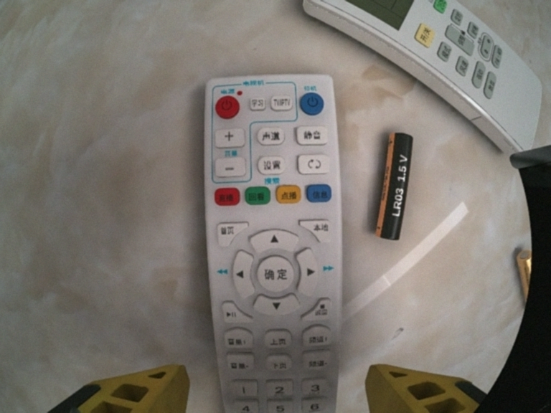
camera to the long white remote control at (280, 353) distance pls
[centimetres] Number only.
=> 9.3
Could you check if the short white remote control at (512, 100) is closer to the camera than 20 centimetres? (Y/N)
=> Y
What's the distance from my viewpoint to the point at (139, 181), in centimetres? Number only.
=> 11.0
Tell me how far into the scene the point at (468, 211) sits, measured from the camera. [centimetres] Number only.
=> 11.1
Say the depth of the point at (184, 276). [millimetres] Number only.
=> 112
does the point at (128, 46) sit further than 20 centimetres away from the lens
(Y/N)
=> N
